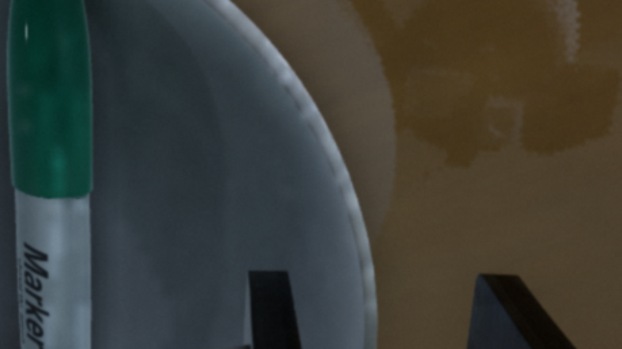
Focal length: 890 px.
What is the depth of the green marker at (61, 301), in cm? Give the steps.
Physical size ≈ 1.9 cm
Edge pixels: (19, 303), (90, 301)
Size in the image = √((90 - 19)² + (303 - 301)²) = 71 px
Depth = focal length × physical size / size in the image = 890 × 1.9 / 71 = 23.8 cm
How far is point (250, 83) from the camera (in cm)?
21.9
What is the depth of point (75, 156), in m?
0.22
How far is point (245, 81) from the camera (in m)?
0.22
